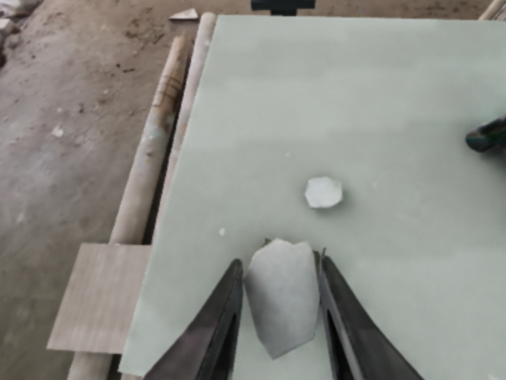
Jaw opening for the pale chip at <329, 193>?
2.5 cm wide.
